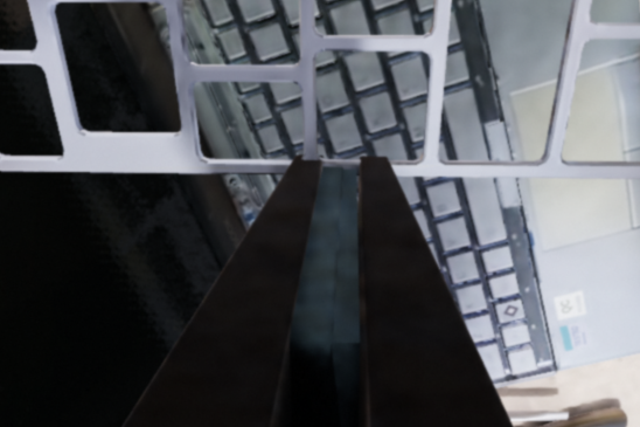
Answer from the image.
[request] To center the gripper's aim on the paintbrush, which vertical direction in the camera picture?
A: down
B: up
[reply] A
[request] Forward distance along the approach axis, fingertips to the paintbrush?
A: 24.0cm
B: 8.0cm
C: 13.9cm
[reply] C
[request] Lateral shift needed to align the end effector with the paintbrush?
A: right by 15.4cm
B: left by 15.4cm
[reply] A
